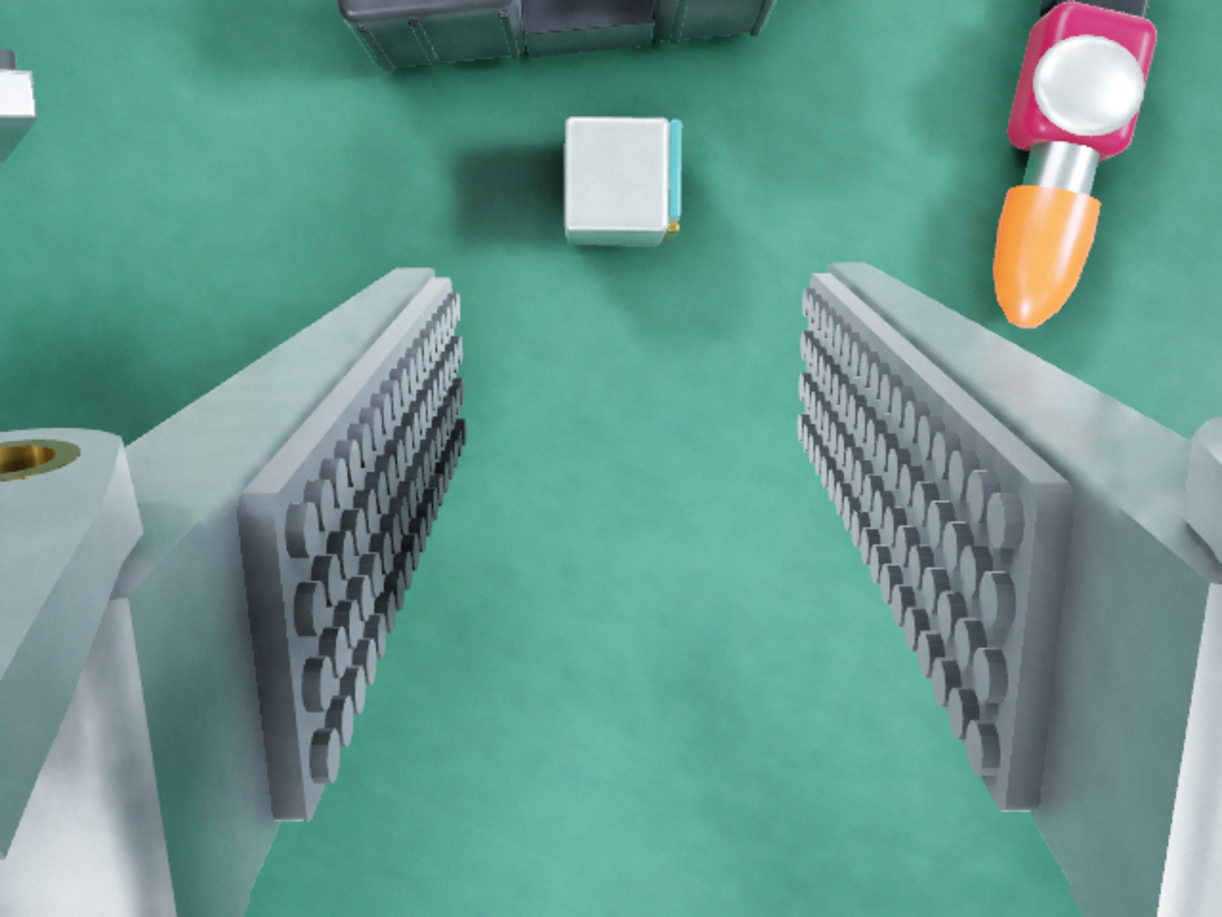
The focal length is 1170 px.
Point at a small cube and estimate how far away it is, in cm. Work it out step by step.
Location: (640, 178)
Opposite edges: (565, 181), (681, 181)
Size in pixels = 681 - 565 = 116 px
Real size ≈ 1.6 cm
Distance from the camera = focal length * real size / size in pixels = 1170 * 1.6 / 116 = 16.1 cm
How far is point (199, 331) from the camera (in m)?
0.181
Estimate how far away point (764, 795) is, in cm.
18.6
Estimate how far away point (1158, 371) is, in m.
0.182
